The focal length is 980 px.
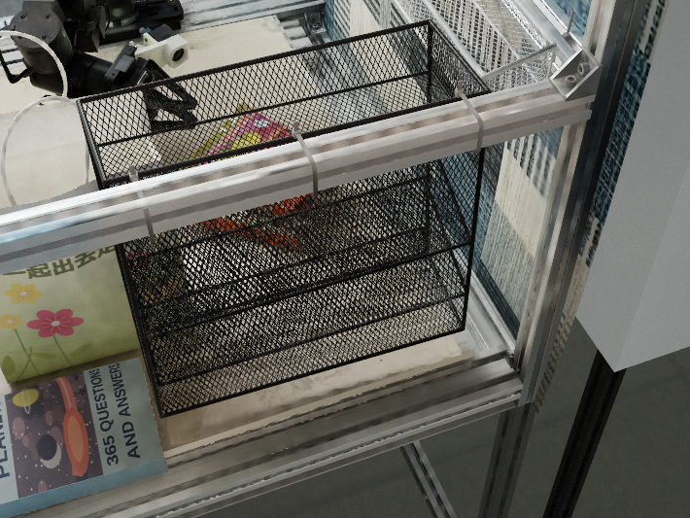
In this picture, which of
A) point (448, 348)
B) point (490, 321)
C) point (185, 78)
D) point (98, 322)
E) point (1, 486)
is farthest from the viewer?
point (490, 321)

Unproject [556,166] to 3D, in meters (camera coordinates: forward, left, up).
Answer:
(0.890, -0.194, 0.084)

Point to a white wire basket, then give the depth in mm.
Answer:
(434, 12), 879 mm

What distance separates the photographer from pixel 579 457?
134.3 cm

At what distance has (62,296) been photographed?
0.97 metres

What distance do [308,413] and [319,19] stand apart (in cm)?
74.5

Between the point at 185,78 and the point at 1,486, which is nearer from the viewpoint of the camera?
the point at 185,78

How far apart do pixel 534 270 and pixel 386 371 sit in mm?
204

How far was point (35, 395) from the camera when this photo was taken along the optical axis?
101.6cm

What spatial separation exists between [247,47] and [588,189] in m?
0.74

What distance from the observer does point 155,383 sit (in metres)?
0.90

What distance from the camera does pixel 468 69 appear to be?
82.3 centimetres

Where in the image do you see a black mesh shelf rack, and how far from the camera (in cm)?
(93,150), 76.0 cm

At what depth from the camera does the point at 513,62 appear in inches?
32.57

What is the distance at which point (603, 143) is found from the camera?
84.7 cm

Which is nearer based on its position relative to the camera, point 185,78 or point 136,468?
point 185,78

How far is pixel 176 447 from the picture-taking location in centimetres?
101.3

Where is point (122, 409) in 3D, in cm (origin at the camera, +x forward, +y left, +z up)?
(100.9, 22.7, -15.4)

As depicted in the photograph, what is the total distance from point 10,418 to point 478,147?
21.92 inches

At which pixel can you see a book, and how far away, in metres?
[2, 474], 0.961 metres
